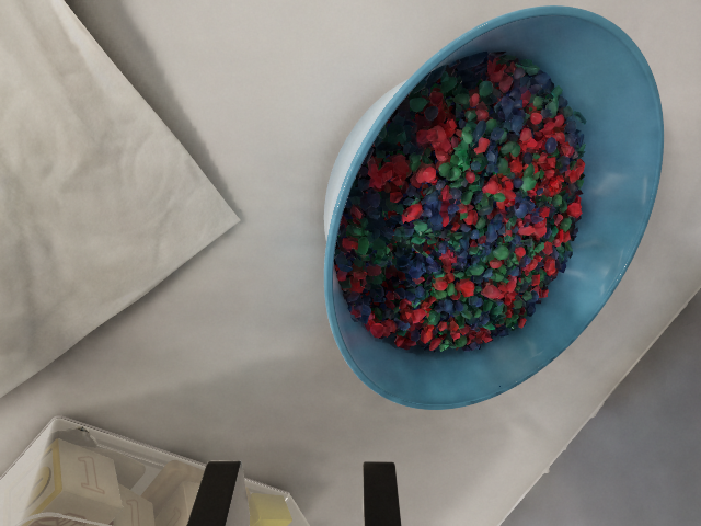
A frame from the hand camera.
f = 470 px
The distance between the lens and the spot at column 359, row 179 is 191 millimeters.
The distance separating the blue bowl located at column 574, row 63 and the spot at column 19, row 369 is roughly 262 millimeters.
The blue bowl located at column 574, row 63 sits 196 millimeters from the camera.
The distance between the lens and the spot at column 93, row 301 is 191 millimeters.
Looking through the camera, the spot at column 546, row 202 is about 217 millimeters away.
